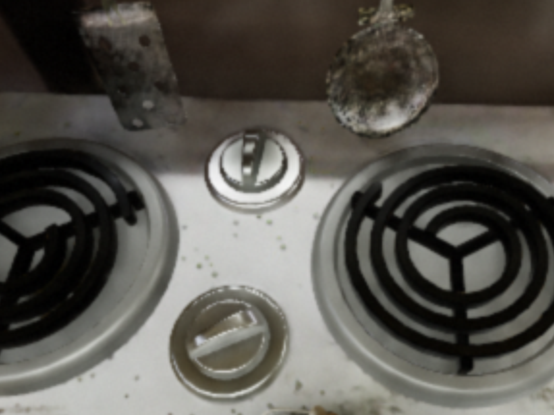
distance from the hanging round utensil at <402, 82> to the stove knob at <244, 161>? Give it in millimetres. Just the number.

86

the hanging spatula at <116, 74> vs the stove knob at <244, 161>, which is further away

stove knob

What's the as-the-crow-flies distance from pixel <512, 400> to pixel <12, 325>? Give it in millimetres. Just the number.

222

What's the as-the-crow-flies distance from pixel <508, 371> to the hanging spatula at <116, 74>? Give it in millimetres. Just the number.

196

